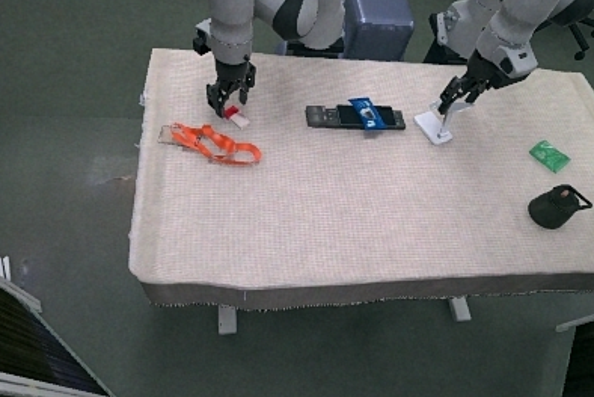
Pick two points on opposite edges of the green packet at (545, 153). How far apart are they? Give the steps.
Actual span ≈ 9.6 cm
Endpoints: (535, 145), (563, 167)
Span in pixels = √((563 − 535)² + (167 − 145)²) = 36 px
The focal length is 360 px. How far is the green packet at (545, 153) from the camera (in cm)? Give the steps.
Distance from the camera = focal length × actual span / span in pixels = 360 × 9.6 / 36 = 96.0 cm
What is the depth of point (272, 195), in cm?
86.8
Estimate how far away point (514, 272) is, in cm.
85.7
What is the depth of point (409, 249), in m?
0.849
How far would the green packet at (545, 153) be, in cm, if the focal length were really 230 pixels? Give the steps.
Distance from the camera = focal length × actual span / span in pixels = 230 × 9.6 / 36 = 61.3 cm
